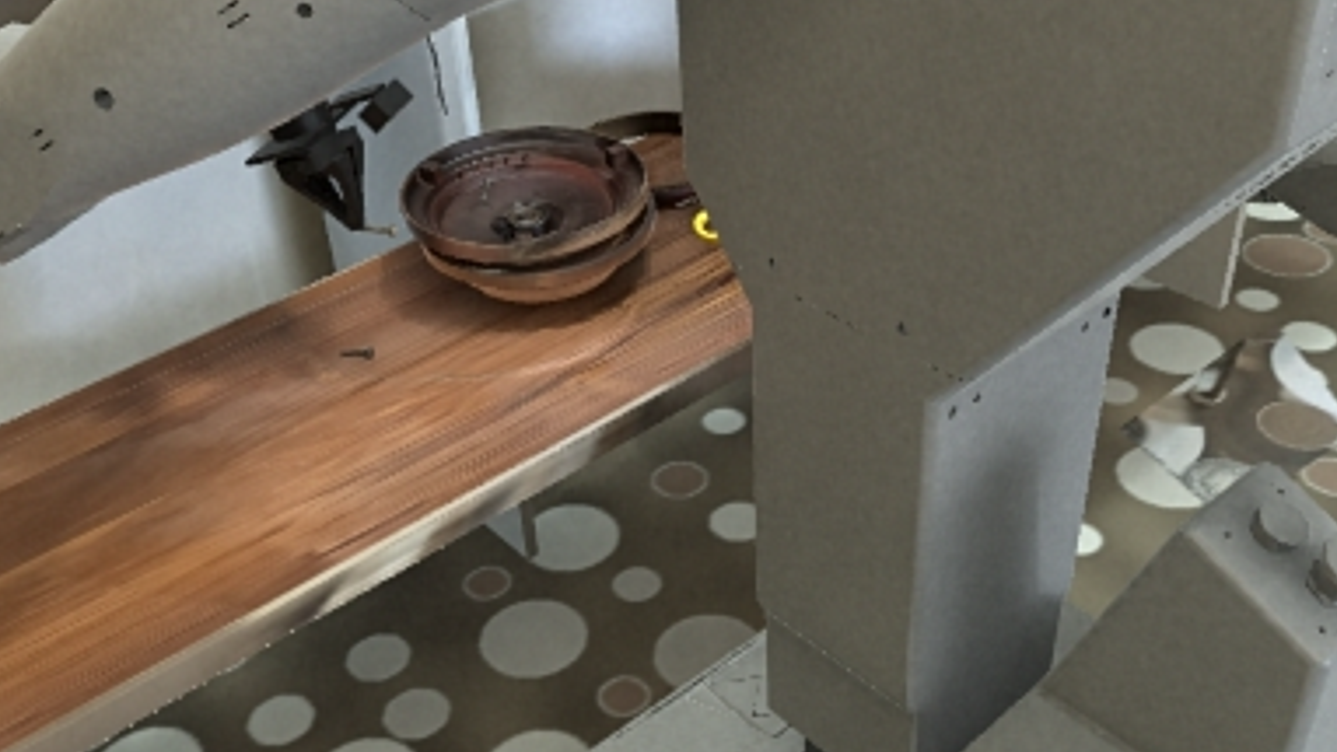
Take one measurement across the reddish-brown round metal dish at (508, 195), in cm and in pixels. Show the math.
Physical span: about 24.0 cm
Edges: (399, 195), (646, 195)
Apparent span = 646 - 399 = 247 px
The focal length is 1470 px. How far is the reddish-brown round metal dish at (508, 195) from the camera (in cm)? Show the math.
Distance from the camera = focal length * physical span / apparent span = 1470 * 24.0 / 247 = 142.8 cm
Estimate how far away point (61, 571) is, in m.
1.106
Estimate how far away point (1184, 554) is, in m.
0.812
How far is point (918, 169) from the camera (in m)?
0.774
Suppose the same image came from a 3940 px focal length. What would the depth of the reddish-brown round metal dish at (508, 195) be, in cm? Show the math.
Distance from the camera = focal length * physical span / apparent span = 3940 * 24.0 / 247 = 382.8 cm
